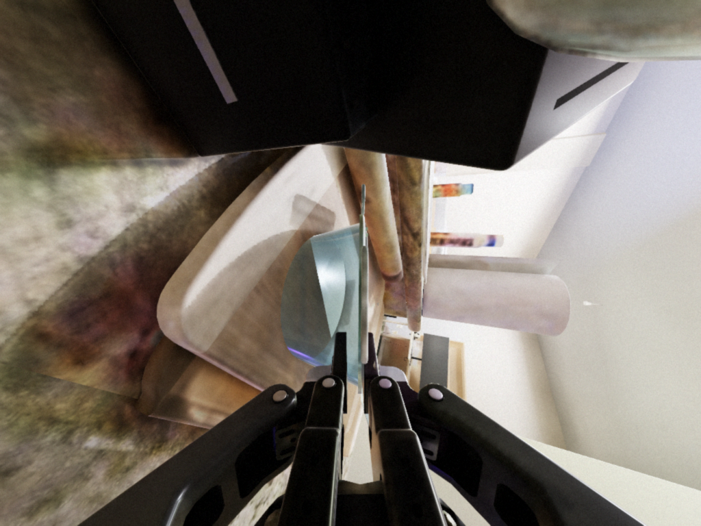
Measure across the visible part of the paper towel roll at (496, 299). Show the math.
True span ≈ 16.4 cm
Edges: (495, 327), (499, 256)
Span in pixels = sqrt((499 - 495)^2 + (327 - 256)^2) = 71 px
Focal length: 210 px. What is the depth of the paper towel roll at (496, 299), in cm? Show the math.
Distance = focal length * true span / span in pixels = 210 * 16.4 / 71 = 48.5 cm
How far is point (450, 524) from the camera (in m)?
0.049
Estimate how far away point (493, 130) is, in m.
0.070
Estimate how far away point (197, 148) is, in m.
0.120
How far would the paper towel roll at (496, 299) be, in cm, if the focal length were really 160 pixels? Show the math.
Distance = focal length * true span / span in pixels = 160 * 16.4 / 71 = 37.0 cm
